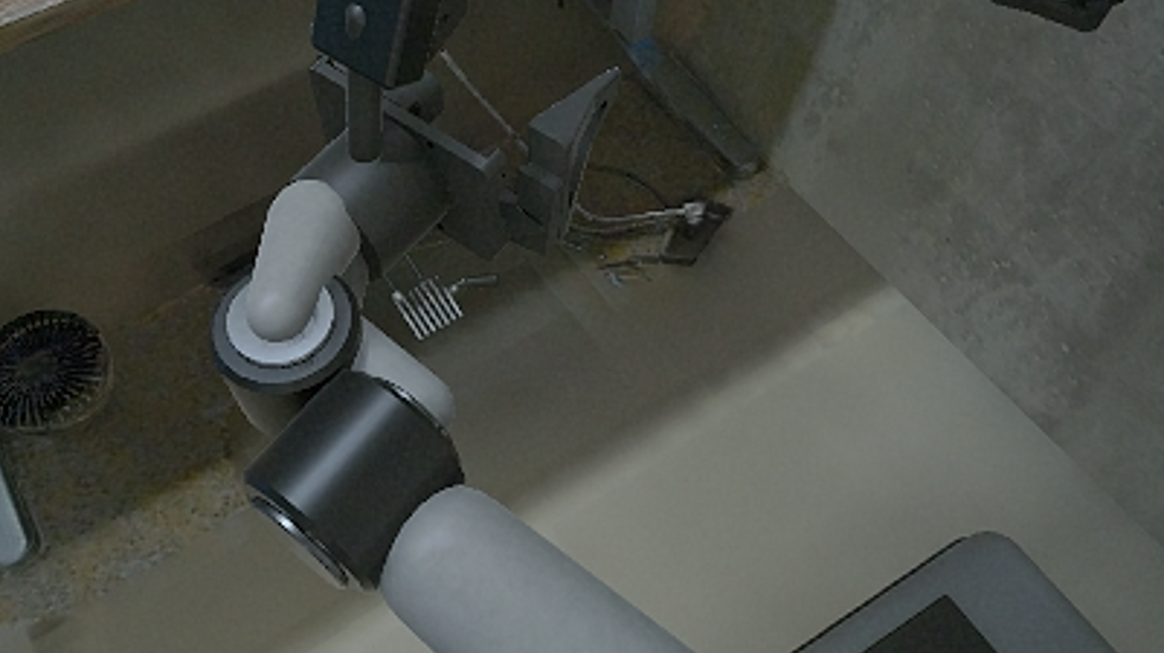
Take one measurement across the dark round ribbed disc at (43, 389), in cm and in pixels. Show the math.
Physical size ~ 20.9 cm
Edge pixels: (43, 310), (43, 437)
Apparent size = 437 - 310 = 127 px
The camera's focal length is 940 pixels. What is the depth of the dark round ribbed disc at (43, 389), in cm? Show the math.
Depth = focal length * physical size / apparent size = 940 * 20.9 / 127 = 154.7 cm
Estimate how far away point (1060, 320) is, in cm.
130.9
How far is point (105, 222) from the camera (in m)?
1.721
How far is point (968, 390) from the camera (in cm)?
148.6
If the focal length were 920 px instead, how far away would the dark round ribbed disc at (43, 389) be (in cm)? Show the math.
Depth = focal length * physical size / apparent size = 920 * 20.9 / 127 = 151.4 cm
